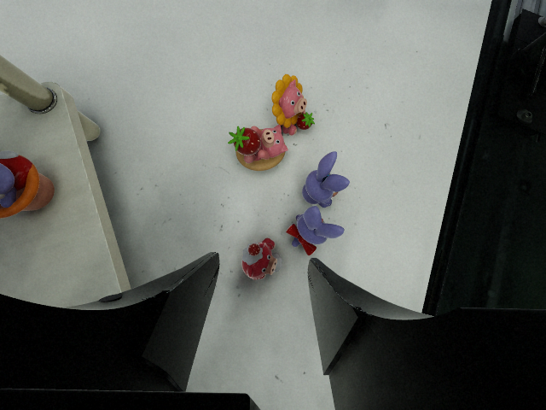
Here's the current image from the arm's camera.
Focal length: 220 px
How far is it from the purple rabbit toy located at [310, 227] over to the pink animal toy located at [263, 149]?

~0.113 metres

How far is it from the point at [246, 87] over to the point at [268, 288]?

~0.268 metres

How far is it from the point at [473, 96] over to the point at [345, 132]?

~0.227 metres

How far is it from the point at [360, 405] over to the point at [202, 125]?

~0.302 metres

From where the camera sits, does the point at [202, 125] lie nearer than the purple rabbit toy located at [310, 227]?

no

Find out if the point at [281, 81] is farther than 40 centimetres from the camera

no

